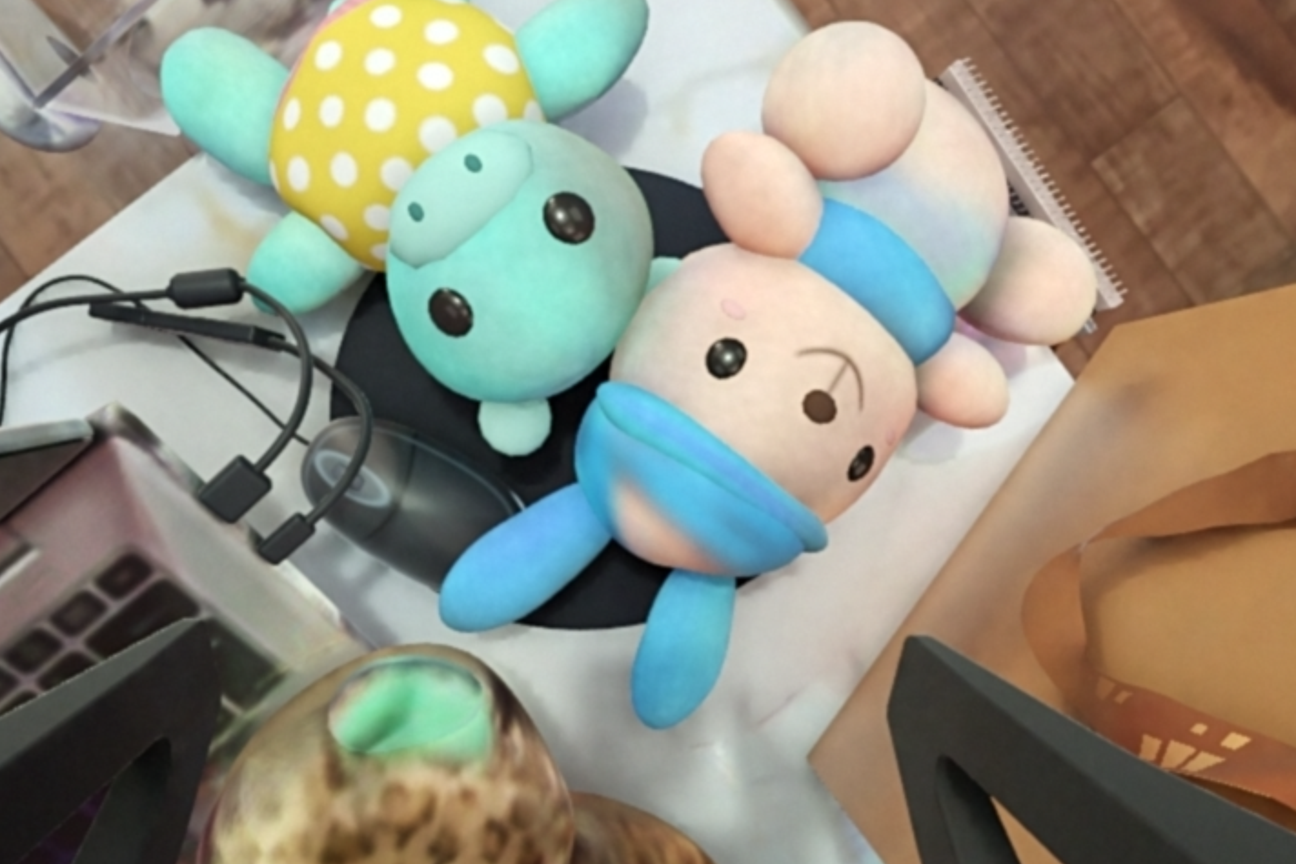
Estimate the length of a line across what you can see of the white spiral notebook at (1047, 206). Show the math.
Physical span ≈ 27.4 cm
Edges: (952, 65), (1115, 305)
Span in the image = √((1115 - 952)² + (305 - 65)²) = 290 px
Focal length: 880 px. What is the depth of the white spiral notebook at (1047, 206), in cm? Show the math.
Distance from the camera = focal length × physical span / span in the image = 880 × 27.4 / 290 = 83.1 cm
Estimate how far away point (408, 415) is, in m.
0.36
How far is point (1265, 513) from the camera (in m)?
0.20
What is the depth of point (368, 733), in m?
0.23
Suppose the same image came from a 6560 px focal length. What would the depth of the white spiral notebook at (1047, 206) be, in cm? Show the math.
Distance from the camera = focal length × physical span / span in the image = 6560 × 27.4 / 290 = 619.8 cm
